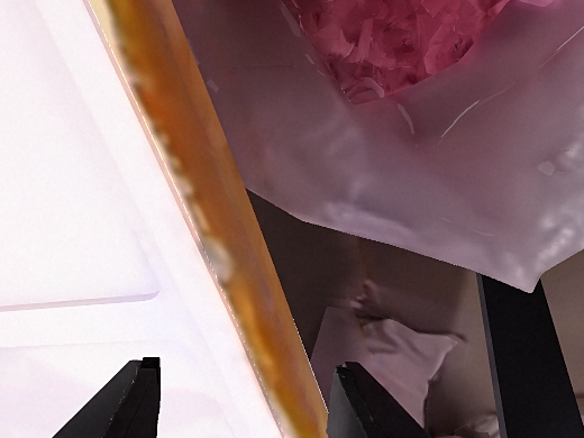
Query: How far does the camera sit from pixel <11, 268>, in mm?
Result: It's 195 mm away.
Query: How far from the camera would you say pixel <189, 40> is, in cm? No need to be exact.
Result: It's 35 cm away.
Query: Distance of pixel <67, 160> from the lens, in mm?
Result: The camera is 162 mm from pixel <67, 160>.
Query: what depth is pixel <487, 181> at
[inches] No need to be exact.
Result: Looks like 14 in.
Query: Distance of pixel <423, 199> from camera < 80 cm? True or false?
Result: true
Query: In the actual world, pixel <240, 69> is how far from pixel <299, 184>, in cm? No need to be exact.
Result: roughly 9 cm
